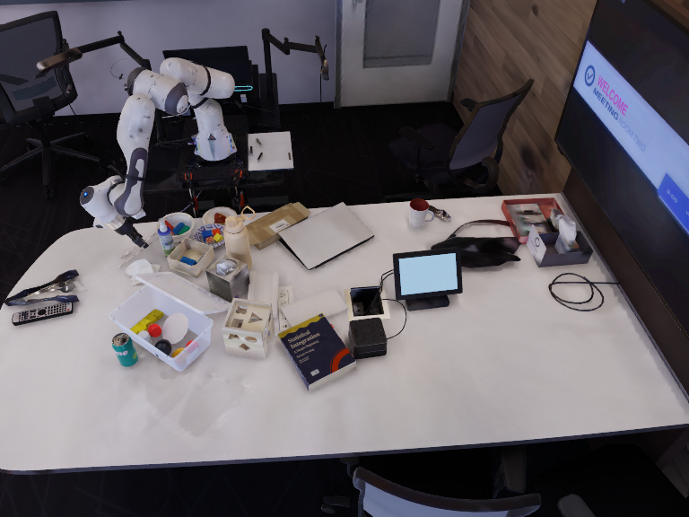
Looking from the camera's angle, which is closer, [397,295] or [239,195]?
[397,295]

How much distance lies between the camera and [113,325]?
2041mm

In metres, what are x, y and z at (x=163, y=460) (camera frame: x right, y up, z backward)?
(-0.544, -0.609, -1.685)

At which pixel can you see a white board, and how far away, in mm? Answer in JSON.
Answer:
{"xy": [271, 146], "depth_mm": 2597}

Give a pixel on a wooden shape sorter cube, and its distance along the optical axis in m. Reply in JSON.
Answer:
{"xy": [243, 335], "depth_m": 1.871}

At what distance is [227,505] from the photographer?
7.639 ft

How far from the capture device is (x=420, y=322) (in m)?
2.080

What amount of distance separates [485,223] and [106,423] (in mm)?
1692

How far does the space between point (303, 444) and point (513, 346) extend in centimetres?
82.7

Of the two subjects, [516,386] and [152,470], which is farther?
[152,470]

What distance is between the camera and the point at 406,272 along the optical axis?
2074 millimetres

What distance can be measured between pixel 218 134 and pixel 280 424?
126.6 cm

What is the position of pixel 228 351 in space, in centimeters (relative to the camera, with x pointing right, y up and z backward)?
(-40.5, -32.4, -195.3)

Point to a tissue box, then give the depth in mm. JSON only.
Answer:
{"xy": [224, 277], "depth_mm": 2041}

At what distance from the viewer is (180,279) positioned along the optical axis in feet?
7.144

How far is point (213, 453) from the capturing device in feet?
5.591

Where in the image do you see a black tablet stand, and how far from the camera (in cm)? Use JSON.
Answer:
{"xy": [442, 274], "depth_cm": 209.3}

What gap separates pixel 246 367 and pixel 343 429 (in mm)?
403

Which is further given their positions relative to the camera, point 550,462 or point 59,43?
point 59,43

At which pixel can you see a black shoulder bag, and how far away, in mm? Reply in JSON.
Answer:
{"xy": [502, 250], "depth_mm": 2299}

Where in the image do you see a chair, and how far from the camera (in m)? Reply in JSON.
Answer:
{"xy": [421, 154], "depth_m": 3.322}

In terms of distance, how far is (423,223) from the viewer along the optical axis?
244.5 centimetres

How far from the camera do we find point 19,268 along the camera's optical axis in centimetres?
325.2
